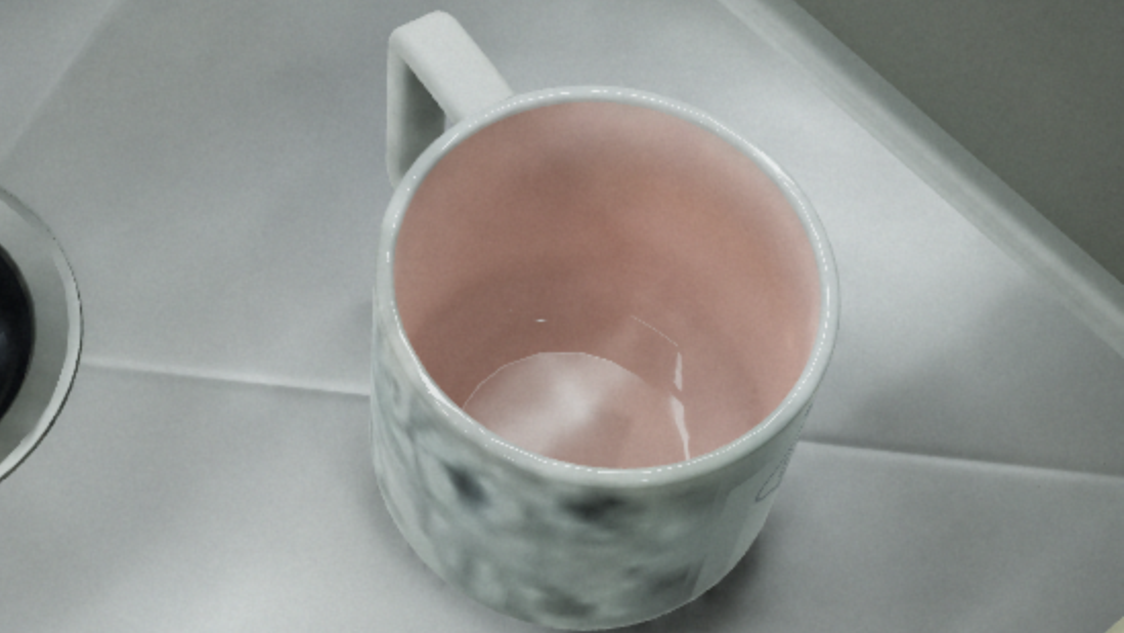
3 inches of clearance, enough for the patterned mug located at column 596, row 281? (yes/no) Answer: no
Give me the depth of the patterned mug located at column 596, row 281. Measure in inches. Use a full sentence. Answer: The distance from the camera to the patterned mug located at column 596, row 281 is 21.7 inches.
